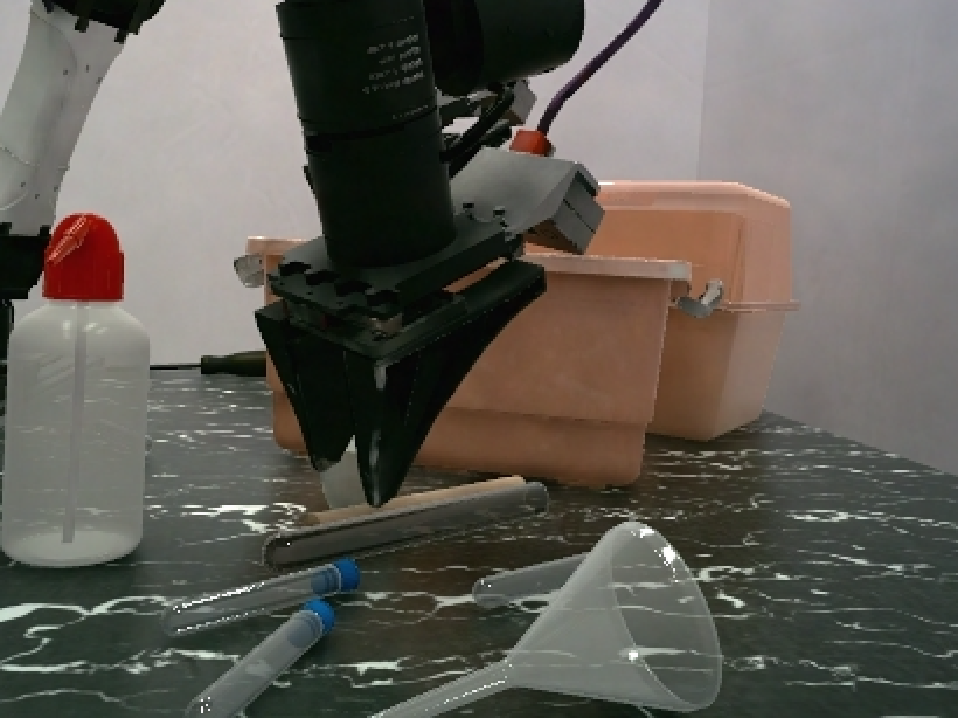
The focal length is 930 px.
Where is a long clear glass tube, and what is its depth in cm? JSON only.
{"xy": [426, 527], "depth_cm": 44.9}
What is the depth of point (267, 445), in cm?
66.6
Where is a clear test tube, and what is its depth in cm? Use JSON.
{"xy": [554, 576], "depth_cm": 39.6}
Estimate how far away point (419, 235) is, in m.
0.374
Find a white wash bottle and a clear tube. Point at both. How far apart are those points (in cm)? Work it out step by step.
White wash bottle: at (89, 454), depth ≈ 39.3 cm
Clear tube: at (288, 588), depth ≈ 36.1 cm
Offset in the image plane ≈ 10.0 cm
Depth offset = 39.3 − 36.1 = 3.2 cm
Total distance = √(offset in the image plane² + depth offset²) = √(10.0² + 3.2²) = 10.5 cm
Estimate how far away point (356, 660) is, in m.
0.322
